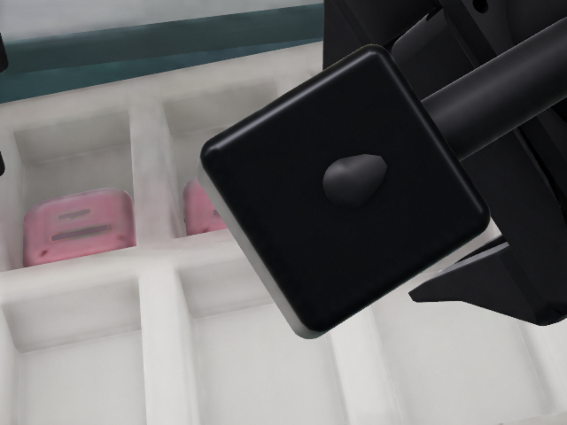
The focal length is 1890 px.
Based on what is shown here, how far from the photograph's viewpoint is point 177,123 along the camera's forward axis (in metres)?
0.770

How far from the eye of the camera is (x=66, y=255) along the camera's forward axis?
26.85 inches

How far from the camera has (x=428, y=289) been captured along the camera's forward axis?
47.3 centimetres

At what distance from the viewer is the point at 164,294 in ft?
2.088

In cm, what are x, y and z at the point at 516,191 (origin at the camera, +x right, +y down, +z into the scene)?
(5.0, -0.4, 41.0)

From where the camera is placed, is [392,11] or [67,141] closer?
[392,11]

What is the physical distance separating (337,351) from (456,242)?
245 mm

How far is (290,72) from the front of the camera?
2.514 ft

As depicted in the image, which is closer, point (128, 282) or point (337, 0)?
point (337, 0)

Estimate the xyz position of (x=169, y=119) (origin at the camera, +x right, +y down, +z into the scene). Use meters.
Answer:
(-0.046, -0.038, 0.769)

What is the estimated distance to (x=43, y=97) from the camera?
30.89 inches

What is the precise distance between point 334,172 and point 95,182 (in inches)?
16.22

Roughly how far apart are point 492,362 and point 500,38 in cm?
23.2

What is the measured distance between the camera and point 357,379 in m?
0.576

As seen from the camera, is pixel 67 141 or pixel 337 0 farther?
pixel 67 141

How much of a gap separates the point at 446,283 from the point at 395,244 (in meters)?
0.110

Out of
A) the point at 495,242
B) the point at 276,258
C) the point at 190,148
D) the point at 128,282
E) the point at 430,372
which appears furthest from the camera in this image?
the point at 190,148

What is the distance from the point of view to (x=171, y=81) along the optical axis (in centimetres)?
77.8

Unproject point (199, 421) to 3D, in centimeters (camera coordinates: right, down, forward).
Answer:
(-2.7, 6.7, 60.5)

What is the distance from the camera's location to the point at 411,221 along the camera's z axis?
35.1 cm

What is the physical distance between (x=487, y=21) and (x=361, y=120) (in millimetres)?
58

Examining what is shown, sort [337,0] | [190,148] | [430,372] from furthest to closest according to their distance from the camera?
[190,148] → [430,372] → [337,0]
